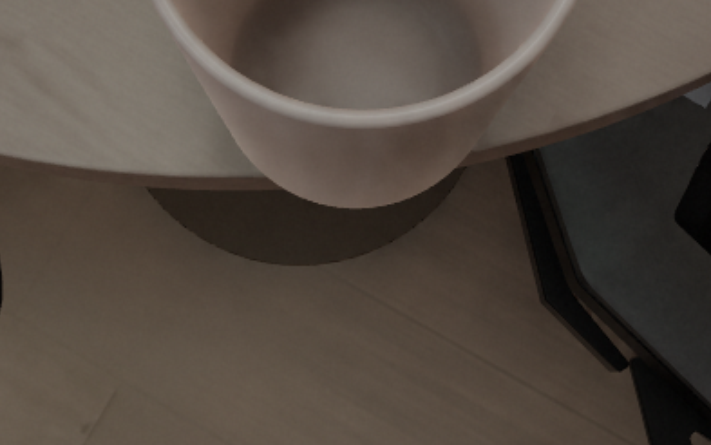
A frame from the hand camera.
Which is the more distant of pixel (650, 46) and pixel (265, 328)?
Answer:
pixel (265, 328)
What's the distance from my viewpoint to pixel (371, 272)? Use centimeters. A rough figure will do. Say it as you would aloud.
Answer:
one hundred one centimetres
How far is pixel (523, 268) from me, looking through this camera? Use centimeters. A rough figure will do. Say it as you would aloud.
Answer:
one hundred two centimetres
